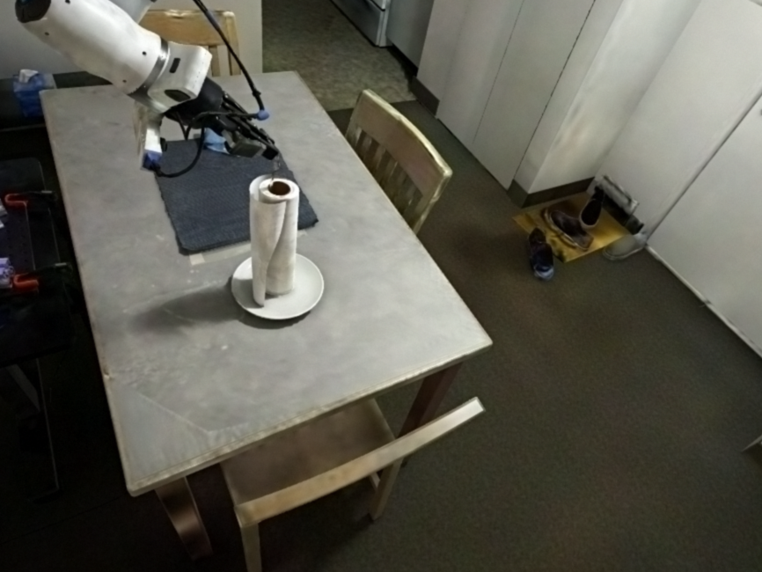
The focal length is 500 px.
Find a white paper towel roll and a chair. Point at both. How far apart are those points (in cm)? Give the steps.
White paper towel roll: pixel (267, 211), depth ≈ 88.1 cm
Chair: pixel (360, 442), depth ≈ 124.3 cm
Gap in the image plane ≈ 54.0 cm
Depth gap = 124.3 - 88.1 = 36.2 cm
Straight-line distance = √(gap in the image plane² + depth gap²) = √(54.0² + 36.2²) = 65.0 cm
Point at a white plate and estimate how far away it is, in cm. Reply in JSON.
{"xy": [312, 293], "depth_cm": 110.9}
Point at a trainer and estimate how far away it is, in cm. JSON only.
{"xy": [543, 266], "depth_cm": 237.4}
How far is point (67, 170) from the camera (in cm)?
122.7
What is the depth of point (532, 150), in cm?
252.9
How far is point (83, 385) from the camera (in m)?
1.653
